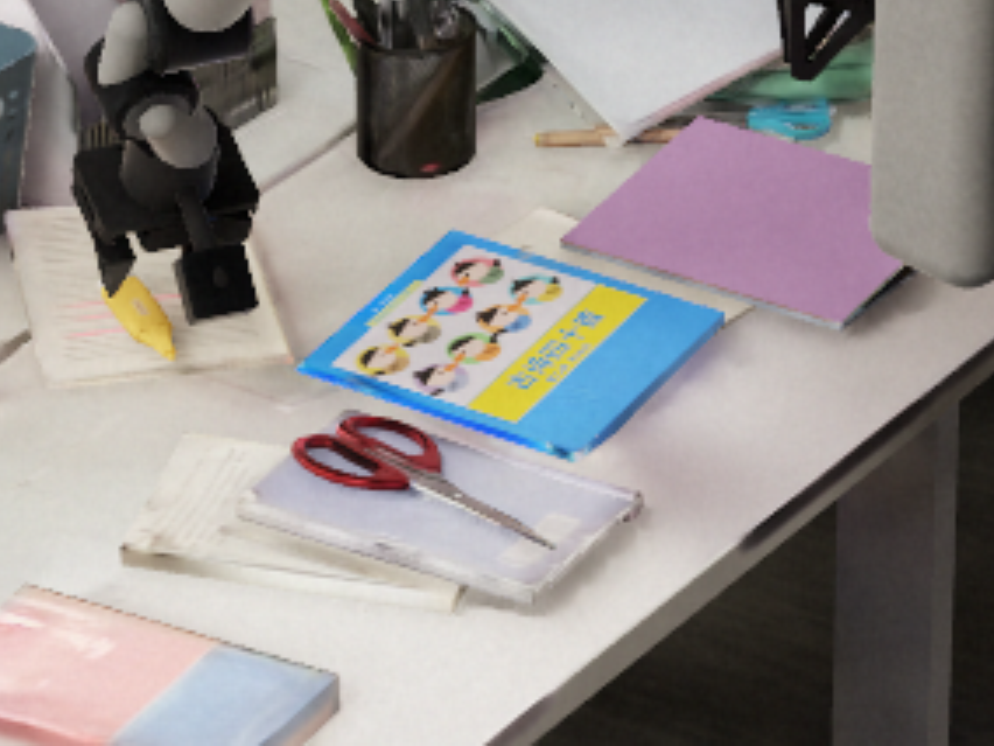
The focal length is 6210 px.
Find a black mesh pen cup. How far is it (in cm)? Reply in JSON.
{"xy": [404, 138], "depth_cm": 407.5}
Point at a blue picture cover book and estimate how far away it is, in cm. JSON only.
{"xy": [558, 327], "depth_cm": 387.4}
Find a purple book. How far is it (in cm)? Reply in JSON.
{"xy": [785, 225], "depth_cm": 399.5}
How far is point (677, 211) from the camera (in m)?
4.014
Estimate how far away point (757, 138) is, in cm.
409.1
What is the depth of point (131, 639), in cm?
351.4
